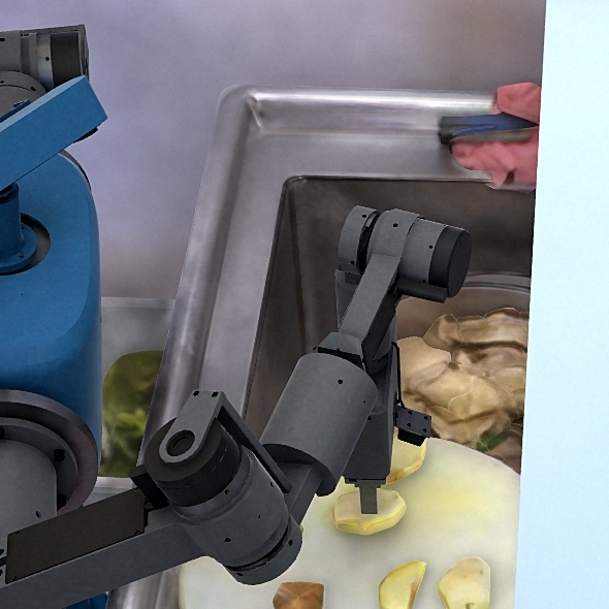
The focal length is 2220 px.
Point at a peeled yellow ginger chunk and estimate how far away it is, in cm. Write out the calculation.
Location: (389, 593)
Opposite edges: (380, 583), (416, 594)
Size in pixels = √((416 - 380)² + (594 - 583)²) = 38 px
True size ≈ 3.6 cm
Depth = focal length · true size / size in pixels = 2220 · 3.6 / 38 = 210.3 cm
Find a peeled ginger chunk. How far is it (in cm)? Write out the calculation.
Location: (469, 595)
Opposite edges: (436, 588), (490, 588)
Size in pixels = 490 - 436 = 54 px
True size ≈ 4.9 cm
Depth = focal length · true size / size in pixels = 2220 · 4.9 / 54 = 201.4 cm
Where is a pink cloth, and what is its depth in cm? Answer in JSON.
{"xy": [493, 152], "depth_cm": 263.8}
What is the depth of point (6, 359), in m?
1.900
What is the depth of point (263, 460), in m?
1.708
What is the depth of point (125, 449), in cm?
274.6
